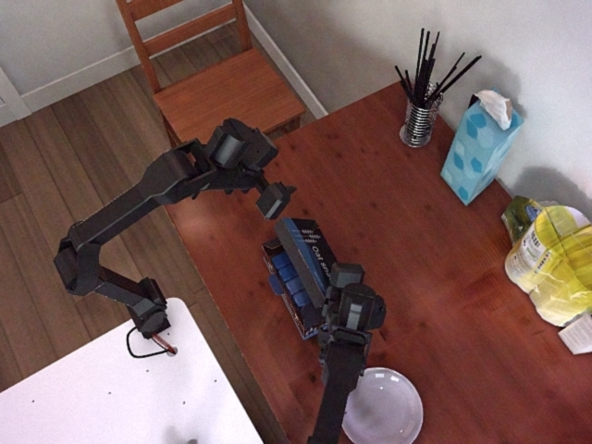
The range from the camera to the blue tissue box at [494, 140] is 1.3 m.
The z-distance from the camera to the point at [377, 394] is 1.2 m.
The distance from the camera to the point at [36, 0] is 2.2 m.
The camera is separated from the point at [30, 264] by 2.2 m.
From the camera's viewpoint, the farther of the metal wire holder at [405, 139] and the point at [14, 28] is the point at [14, 28].
The distance between the lens and the chair at [236, 77] is 2.1 m.
The straight-line distance between the chair at [236, 77] and the blue tissue box at [494, 140] is 1.1 m.
